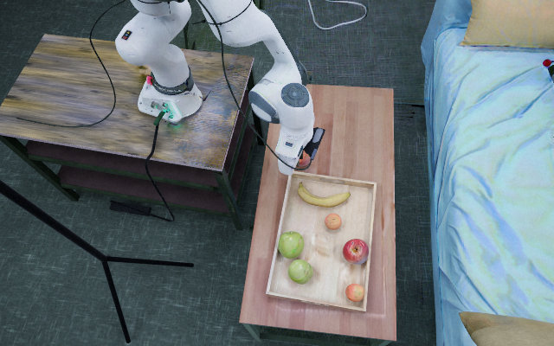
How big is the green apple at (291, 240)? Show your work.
Real size: about 8.3 cm
Edges: (291, 231), (291, 258)
Apparent size = 258 - 231 = 27 px
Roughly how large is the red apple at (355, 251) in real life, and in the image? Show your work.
Real size: about 7.5 cm
Edges: (355, 238), (355, 264)
Apparent size = 264 - 238 = 26 px
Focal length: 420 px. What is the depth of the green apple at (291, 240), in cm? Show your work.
Depth = focal length * real size / apparent size = 420 * 8.3 / 27 = 129.1 cm
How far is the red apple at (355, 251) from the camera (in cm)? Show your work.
Depth = focal length * real size / apparent size = 420 * 7.5 / 26 = 121.2 cm
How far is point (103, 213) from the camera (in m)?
1.957
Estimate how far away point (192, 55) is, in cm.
159.6
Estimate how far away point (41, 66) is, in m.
1.595
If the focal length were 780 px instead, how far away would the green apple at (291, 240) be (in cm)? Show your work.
Depth = focal length * real size / apparent size = 780 * 8.3 / 27 = 239.8 cm
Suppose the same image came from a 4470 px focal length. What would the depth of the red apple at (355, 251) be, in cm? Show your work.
Depth = focal length * real size / apparent size = 4470 * 7.5 / 26 = 1289.4 cm
